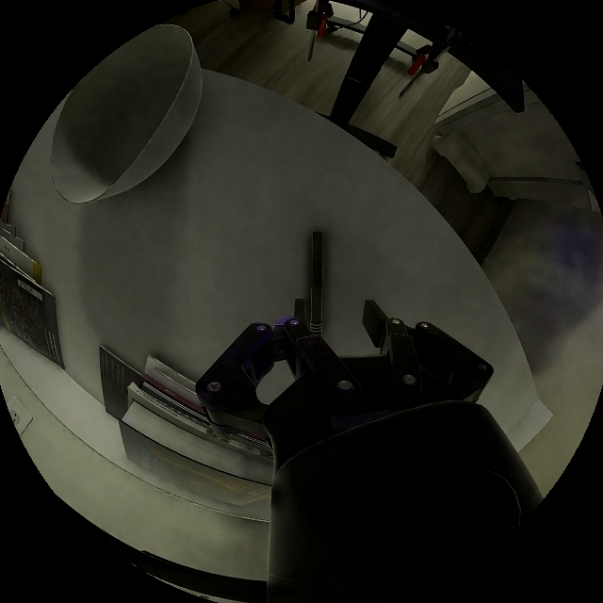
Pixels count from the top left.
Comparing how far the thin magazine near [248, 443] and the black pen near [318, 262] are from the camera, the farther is the thin magazine.
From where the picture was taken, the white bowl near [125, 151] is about 0.128 metres away.
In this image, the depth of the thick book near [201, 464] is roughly 0.190 metres.
